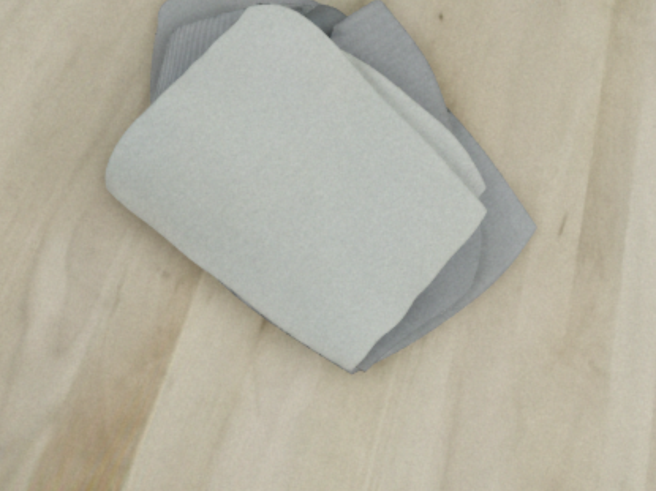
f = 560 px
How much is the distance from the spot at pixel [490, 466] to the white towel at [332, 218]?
202 mm
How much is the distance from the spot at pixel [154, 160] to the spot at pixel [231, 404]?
151 mm
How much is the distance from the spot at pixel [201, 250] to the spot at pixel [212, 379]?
78 mm
